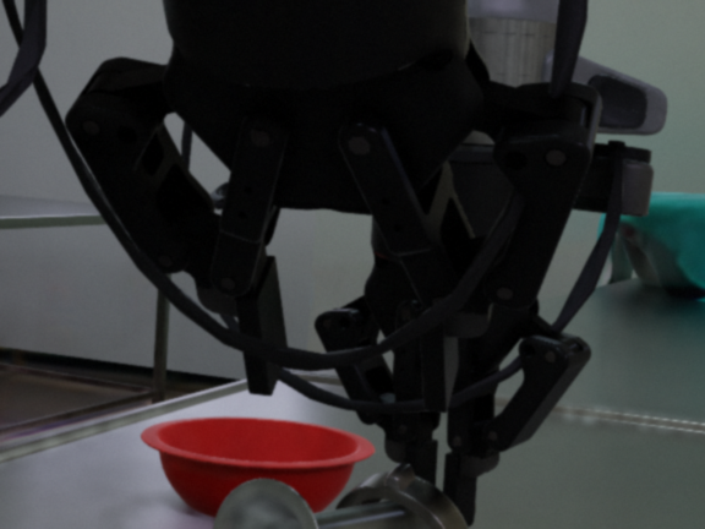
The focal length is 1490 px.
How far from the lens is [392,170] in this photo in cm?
37.6

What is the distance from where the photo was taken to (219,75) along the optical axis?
348mm

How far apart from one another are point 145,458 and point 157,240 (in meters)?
0.898

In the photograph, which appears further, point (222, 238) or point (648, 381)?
point (648, 381)

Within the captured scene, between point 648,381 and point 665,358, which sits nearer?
point 648,381

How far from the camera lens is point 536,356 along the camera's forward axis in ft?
2.145

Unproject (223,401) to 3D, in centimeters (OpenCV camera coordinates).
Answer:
(-13.8, 14.6, 158.8)

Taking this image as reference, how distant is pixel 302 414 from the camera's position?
5.064ft

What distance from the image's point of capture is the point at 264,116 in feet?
1.235

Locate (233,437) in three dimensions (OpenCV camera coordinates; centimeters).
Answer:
(-9.7, 14.1, 121.0)

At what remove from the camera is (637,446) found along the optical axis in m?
1.501

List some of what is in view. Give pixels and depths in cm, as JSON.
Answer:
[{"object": "metal locking ring", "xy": [421, 496], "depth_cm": 65.5}]

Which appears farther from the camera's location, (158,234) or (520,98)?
(158,234)

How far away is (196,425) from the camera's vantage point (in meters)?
1.194

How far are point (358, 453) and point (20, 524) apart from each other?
0.825 feet

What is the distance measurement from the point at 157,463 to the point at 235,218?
903mm

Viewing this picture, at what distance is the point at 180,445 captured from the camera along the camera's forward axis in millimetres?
1177

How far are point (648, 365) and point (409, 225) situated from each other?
1.769 m
